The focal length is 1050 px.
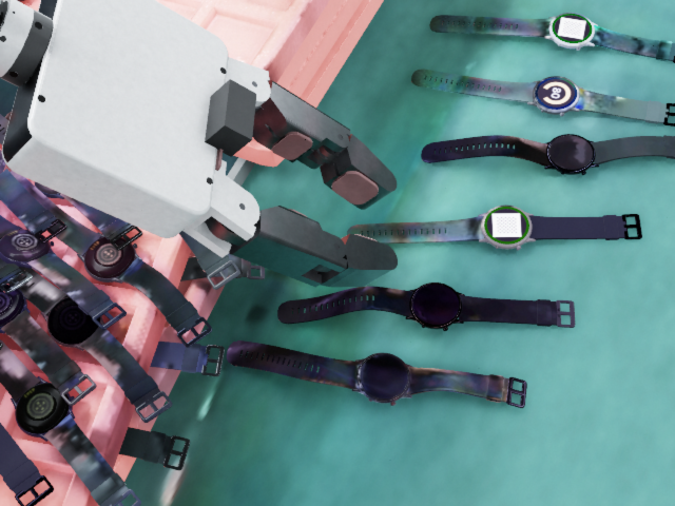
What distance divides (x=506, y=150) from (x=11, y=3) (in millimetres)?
472

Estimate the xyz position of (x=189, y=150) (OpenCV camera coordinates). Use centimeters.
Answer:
(-9.6, -6.6, 67.8)

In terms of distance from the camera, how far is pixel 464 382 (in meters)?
0.84

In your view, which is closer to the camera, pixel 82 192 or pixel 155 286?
pixel 82 192

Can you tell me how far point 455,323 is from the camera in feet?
2.86

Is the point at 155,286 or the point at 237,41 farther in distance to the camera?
the point at 237,41

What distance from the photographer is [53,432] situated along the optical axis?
0.79 m

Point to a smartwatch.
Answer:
[175,308]

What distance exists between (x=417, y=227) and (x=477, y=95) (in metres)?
0.16

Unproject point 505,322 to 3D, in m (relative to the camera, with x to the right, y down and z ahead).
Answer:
(0.140, 0.057, 0.871)

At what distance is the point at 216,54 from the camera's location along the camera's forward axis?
734mm

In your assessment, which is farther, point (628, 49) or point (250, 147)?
point (628, 49)

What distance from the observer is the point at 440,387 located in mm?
839

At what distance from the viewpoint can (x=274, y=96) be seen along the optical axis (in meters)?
0.76

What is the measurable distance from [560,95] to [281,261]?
390mm

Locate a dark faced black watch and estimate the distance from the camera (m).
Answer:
(387,375), 0.848 m

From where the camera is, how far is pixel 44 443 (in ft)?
2.61

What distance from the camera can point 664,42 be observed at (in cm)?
101.4

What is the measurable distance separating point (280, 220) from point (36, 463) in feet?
0.88
